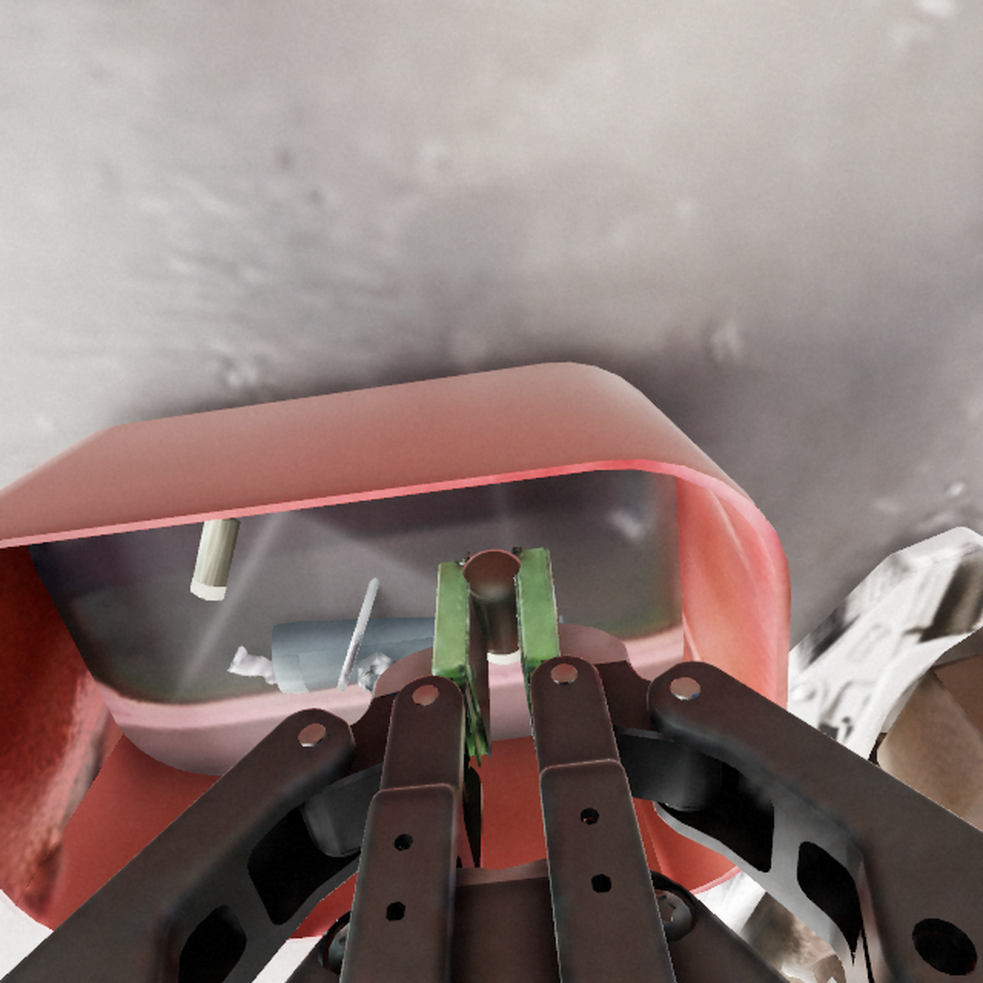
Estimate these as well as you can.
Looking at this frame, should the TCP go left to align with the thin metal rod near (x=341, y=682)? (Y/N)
Y
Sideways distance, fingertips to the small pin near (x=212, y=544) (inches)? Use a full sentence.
With respect to the gripper tips, the lateral displacement of the small pin near (x=212, y=544) is 2.9 in to the left.
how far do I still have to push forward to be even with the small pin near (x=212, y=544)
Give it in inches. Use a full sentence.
The gripper's remaining advance to be level with the small pin near (x=212, y=544) is 1.0 in.
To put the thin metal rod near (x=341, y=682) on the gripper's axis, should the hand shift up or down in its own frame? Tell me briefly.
Move down.
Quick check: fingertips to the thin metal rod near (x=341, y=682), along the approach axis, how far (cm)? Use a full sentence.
To be level with the thin metal rod near (x=341, y=682), the gripper must still advance 1.1 cm.
